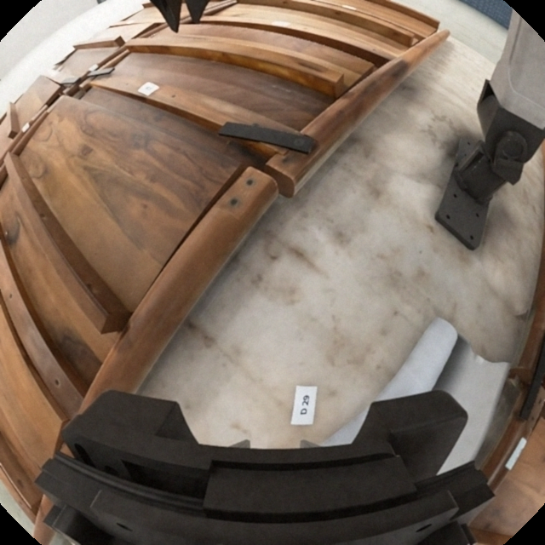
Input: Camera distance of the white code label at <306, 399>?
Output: 7.8 in
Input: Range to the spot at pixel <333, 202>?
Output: 9.9 in
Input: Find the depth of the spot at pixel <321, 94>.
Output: 10.1 in
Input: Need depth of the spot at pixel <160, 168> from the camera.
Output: 8.6 in
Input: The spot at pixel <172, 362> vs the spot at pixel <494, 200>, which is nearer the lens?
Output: the spot at pixel <172, 362>
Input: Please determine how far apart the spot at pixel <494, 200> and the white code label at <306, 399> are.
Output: 14.7 in
